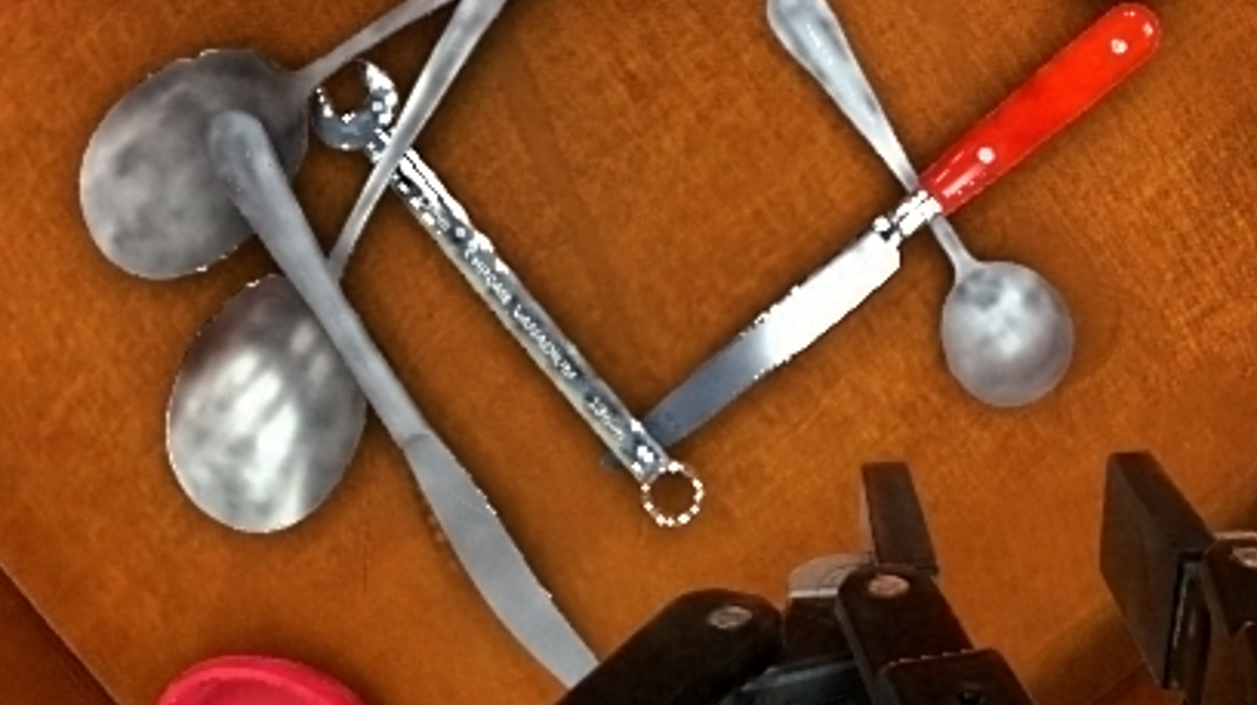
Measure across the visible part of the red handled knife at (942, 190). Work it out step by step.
True size: about 19.3 cm
Edges: (650, 436), (1152, 14)
Size in pixels = sqrt((1152 - 650)^2 + (436 - 14)^2) = 656 px
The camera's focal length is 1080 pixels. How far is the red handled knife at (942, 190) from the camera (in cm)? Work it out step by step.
Distance = focal length * true size / size in pixels = 1080 * 19.3 / 656 = 31.8 cm
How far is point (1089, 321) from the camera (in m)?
0.323
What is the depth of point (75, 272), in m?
0.303
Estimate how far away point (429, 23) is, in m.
0.304
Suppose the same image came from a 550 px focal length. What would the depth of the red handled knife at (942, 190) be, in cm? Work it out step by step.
Distance = focal length * true size / size in pixels = 550 * 19.3 / 656 = 16.2 cm
